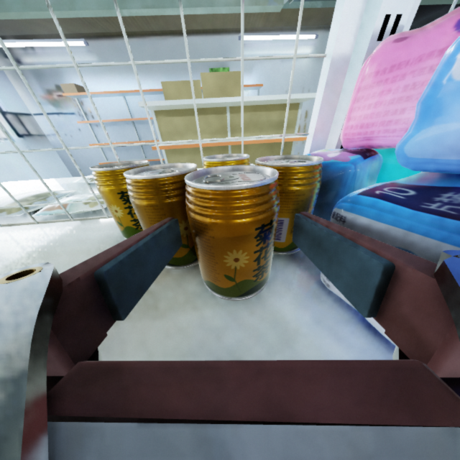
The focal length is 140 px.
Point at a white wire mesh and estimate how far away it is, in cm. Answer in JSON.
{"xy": [63, 37], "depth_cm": 14.6}
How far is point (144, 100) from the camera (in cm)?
17.7
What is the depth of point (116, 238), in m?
0.20
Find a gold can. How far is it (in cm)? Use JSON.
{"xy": [227, 228], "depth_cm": 7.6}
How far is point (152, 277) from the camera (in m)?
0.07
